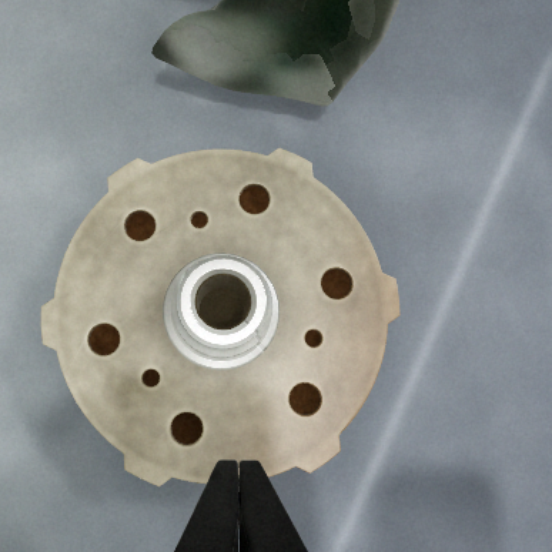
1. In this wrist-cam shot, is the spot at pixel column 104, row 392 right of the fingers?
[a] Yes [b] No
b
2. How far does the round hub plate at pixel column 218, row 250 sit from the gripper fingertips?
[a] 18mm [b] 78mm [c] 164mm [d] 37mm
b
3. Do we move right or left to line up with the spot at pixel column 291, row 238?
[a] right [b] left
a
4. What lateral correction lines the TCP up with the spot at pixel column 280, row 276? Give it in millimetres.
Right: 14mm.
